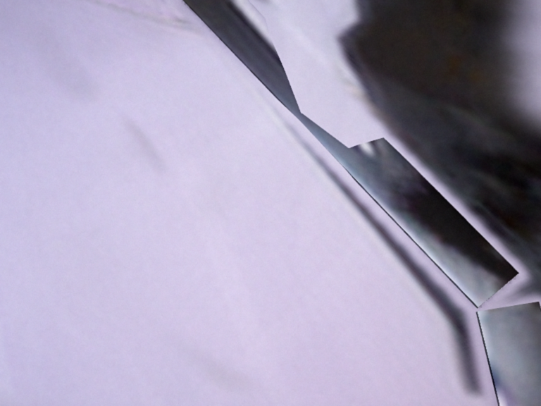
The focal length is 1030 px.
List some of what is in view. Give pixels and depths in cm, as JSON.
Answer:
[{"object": "metal strip", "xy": [439, 226], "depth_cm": 38.2}]

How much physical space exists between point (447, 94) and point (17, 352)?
0.629 feet

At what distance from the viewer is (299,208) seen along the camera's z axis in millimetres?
390

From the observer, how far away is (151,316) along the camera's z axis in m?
0.376

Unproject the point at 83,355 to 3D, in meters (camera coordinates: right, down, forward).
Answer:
(-0.068, 0.055, 0.373)

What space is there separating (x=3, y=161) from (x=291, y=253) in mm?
124

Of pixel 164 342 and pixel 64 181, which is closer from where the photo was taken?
pixel 164 342

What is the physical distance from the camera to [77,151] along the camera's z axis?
410 millimetres

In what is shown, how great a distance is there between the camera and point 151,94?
41.8 cm

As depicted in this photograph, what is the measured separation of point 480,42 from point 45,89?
17.9cm

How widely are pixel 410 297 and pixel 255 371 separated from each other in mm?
62

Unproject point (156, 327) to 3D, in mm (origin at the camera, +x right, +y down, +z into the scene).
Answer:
(-42, 45, 374)

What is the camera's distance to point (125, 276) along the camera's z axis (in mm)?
384

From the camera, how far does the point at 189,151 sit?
0.405 m

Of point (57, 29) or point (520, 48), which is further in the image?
point (57, 29)

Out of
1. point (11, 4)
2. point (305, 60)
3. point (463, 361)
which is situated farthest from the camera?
point (11, 4)

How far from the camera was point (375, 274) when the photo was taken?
0.378m

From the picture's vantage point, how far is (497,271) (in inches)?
14.71
